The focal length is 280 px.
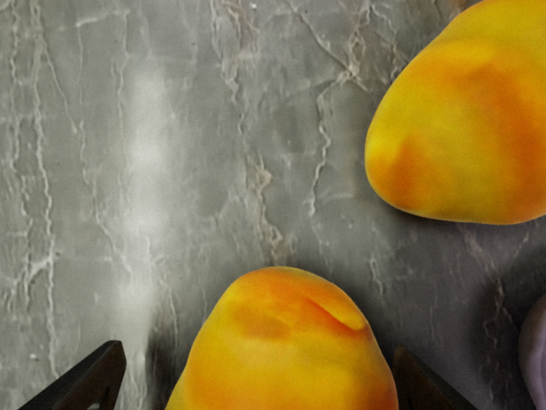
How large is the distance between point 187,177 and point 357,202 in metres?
0.067

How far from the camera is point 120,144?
11.1 centimetres

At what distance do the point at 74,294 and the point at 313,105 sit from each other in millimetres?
120

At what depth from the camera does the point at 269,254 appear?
10.9cm

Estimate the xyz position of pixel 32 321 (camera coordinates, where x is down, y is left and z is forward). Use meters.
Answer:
(0.046, 0.095, 0.105)

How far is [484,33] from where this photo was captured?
7.7 cm

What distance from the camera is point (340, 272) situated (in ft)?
0.356

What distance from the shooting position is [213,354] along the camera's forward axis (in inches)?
2.71

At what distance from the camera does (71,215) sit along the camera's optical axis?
108mm

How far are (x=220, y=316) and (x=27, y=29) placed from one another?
142 mm

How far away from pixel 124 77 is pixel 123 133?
0.076ft

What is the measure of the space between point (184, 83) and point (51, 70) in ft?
0.183

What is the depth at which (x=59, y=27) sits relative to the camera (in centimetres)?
11.4

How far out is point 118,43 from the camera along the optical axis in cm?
11.4

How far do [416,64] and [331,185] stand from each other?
0.046 meters

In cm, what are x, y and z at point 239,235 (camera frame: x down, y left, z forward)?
(1.2, 1.3, 10.9)

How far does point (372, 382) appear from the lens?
0.219ft

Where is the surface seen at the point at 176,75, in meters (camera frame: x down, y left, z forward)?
(-0.052, 0.039, 0.113)
